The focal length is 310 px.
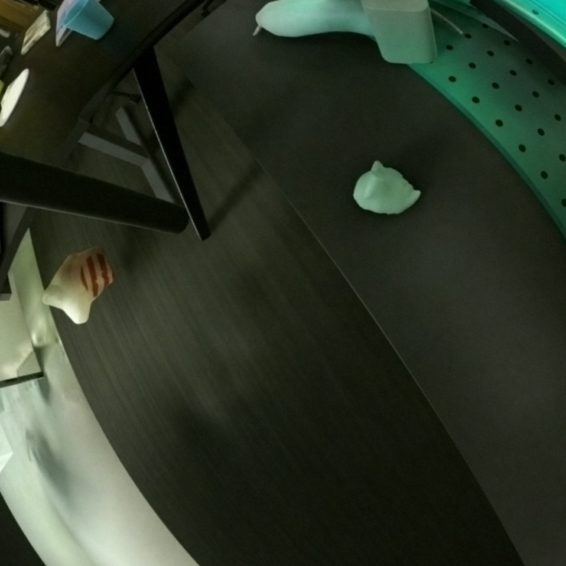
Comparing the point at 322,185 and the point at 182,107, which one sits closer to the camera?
the point at 322,185

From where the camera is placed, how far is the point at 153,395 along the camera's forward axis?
1.26 m

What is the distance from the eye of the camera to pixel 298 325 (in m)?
1.03

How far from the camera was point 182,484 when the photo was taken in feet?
4.00

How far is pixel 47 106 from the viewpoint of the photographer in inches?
17.95

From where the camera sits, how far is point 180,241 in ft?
3.94

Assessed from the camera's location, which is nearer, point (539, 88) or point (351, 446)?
point (539, 88)

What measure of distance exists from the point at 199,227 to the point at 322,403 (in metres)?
0.73

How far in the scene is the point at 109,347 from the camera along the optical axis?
53.84 inches

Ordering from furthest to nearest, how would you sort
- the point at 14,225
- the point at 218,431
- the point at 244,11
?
the point at 218,431 → the point at 14,225 → the point at 244,11

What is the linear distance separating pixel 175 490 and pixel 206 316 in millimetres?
921

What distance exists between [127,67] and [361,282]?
0.49m

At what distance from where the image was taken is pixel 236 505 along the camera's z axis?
1117mm

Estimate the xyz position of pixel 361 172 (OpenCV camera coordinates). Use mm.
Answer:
(58, -83, 219)

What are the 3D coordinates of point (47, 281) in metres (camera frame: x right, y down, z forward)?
(-1.501, -0.014, 1.610)

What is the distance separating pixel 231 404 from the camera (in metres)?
1.12

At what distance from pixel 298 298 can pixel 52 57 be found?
103.3 cm
